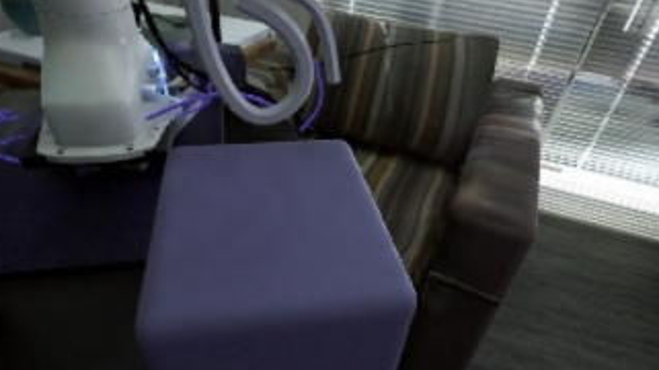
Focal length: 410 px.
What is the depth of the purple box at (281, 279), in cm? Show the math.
True span: about 15.6 cm
Endpoints: (138, 304), (400, 259)
Span in pixels = sqrt((400 - 138)^2 + (304 - 259)^2) = 266 px
Depth = focal length * true span / span in pixels = 410 * 15.6 / 266 = 24.0 cm
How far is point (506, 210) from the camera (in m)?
0.767
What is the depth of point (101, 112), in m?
0.494
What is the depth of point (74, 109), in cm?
48.7
